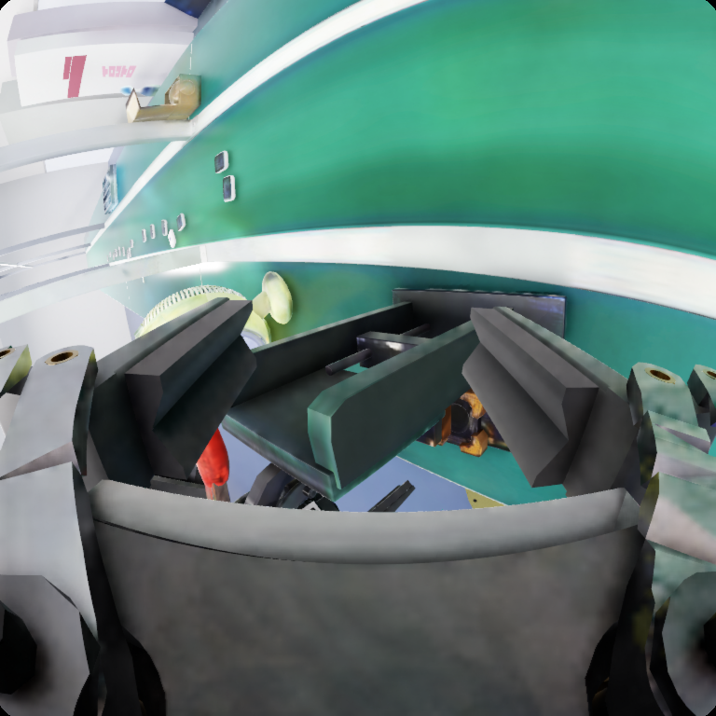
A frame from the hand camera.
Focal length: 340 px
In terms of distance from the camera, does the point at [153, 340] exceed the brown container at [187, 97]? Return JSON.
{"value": false}

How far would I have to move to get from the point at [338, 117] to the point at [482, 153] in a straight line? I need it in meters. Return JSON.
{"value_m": 0.195}

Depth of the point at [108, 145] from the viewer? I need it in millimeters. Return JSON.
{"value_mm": 497}

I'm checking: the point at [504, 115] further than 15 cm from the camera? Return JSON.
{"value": true}

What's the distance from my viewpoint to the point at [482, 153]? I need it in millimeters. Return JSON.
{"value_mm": 257}

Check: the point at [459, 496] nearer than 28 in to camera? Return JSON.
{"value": false}

